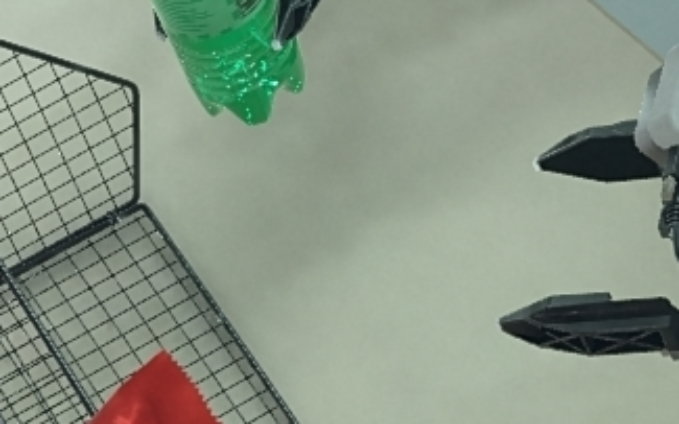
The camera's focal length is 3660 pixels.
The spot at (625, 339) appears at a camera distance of 1.46m.
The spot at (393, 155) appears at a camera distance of 1.79m.
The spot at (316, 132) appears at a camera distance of 1.81m.
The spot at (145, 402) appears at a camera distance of 1.39m.
